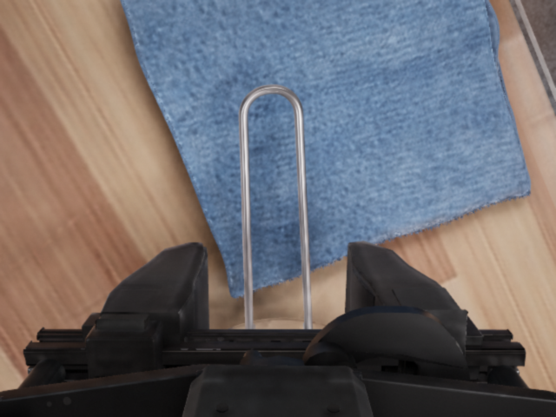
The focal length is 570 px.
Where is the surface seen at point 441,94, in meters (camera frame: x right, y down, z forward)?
(0.049, -0.034, 0.170)

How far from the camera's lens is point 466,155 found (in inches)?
6.89

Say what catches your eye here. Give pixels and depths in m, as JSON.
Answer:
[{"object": "silver pan", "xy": [243, 113], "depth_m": 0.150}]

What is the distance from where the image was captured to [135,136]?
0.180 metres

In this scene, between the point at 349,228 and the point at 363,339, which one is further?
the point at 349,228

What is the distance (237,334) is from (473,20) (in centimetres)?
11.3

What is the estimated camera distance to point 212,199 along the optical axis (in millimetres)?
172

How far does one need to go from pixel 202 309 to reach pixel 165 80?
0.068 m

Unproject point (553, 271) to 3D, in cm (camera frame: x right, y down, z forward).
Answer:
(9.4, 2.1, 19.2)

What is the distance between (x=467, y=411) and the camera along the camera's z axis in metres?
0.095

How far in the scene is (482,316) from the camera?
19.6cm

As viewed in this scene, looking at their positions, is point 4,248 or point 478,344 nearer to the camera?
point 478,344

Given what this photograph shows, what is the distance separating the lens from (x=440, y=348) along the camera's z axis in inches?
4.05

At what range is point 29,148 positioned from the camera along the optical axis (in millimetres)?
180

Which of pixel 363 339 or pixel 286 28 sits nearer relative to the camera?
pixel 363 339

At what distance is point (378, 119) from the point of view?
0.560ft

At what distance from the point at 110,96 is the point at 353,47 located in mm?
76

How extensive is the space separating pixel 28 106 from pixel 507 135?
14.9 cm
